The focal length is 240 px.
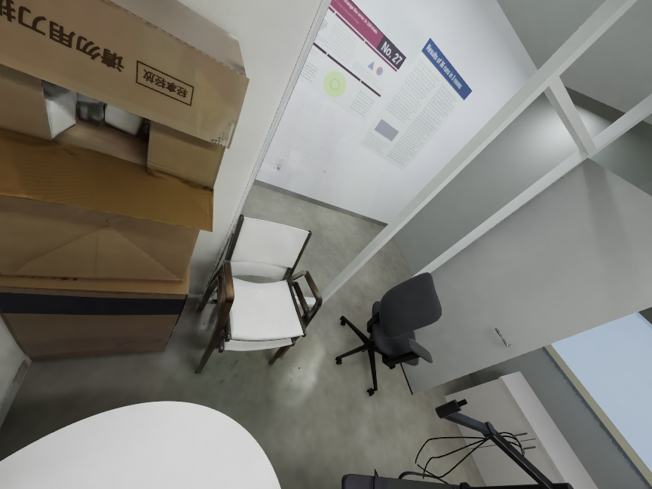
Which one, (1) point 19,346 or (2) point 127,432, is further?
(1) point 19,346

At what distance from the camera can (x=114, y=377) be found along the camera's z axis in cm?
130.6

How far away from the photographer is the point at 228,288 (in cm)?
113.8

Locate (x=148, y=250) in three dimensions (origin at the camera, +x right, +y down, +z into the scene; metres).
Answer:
(-0.667, 0.028, 0.911)

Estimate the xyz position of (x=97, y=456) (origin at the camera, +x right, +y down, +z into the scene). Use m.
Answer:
(-0.630, 0.588, 0.648)

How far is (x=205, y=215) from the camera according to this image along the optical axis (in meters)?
0.692

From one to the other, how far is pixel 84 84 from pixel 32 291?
2.533ft

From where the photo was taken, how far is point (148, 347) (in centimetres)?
138.7

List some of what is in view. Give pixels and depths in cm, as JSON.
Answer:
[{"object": "big carton", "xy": [105, 325], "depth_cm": 107.7}, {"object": "office chair", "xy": [414, 294], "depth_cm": 171.4}]

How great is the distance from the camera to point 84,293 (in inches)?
34.26

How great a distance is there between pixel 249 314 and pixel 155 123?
1.036 meters

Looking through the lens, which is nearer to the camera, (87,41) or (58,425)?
(87,41)

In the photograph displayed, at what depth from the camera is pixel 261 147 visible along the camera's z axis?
1.053 meters

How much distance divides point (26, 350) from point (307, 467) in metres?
1.602

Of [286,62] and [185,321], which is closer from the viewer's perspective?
[286,62]

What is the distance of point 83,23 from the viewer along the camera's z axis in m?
0.437

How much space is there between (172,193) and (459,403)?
3.195 ft

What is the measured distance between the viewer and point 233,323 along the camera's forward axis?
4.086 ft
